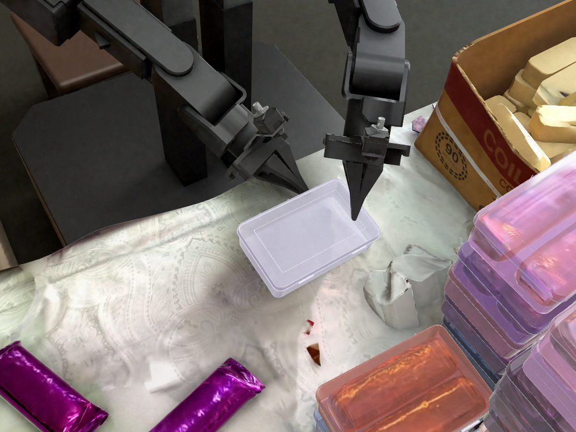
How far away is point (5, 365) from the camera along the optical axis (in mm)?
619

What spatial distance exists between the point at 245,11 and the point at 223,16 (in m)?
0.037

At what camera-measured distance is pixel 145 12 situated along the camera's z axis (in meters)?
0.721

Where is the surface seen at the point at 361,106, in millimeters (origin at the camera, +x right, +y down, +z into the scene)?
(86, -127, 680)

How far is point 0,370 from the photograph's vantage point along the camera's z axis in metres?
0.616

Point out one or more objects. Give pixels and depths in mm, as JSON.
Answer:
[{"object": "purple foil packet", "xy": [15, 362], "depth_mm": 622}, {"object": "translucent plastic box", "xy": [277, 251], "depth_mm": 704}]

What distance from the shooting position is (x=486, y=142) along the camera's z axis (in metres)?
0.692

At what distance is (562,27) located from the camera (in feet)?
2.856

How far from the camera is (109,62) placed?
129.6cm

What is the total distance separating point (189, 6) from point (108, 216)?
0.417 m

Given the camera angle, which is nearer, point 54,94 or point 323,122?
point 323,122

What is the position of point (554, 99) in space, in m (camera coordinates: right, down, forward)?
(0.360, -0.158, 0.783)

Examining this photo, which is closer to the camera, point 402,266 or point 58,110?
point 402,266

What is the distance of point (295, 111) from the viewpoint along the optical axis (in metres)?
1.244

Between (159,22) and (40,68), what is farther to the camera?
(40,68)

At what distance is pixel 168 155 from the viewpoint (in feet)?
3.624

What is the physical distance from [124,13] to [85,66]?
0.626m

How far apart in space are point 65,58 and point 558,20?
993 mm
